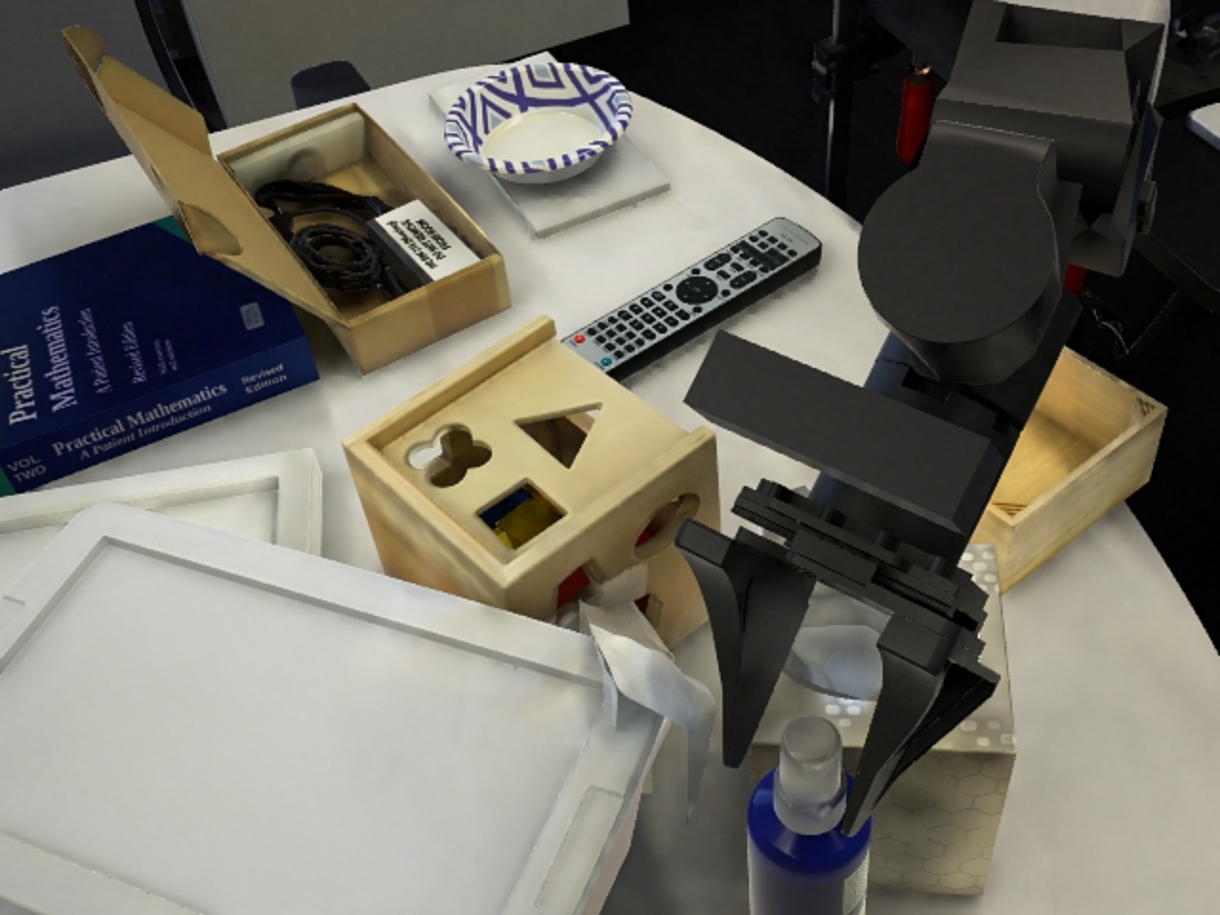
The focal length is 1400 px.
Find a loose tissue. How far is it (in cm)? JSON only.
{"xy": [658, 675], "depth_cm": 61.7}
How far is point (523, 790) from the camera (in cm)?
60.5
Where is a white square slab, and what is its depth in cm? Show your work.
Location: (605, 189)
Edges: (510, 204), (655, 166)
Apparent size = √((655 - 510)² + (204 - 166)²) = 150 px
True size ≈ 11.9 cm
Depth = focal length · true size / apparent size = 1400 · 11.9 / 150 = 111.1 cm
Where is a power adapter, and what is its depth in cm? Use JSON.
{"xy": [427, 252], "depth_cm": 101.5}
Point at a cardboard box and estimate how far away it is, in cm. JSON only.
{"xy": [353, 159], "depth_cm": 115.2}
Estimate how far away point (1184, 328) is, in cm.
201.2
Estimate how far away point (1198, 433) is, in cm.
187.1
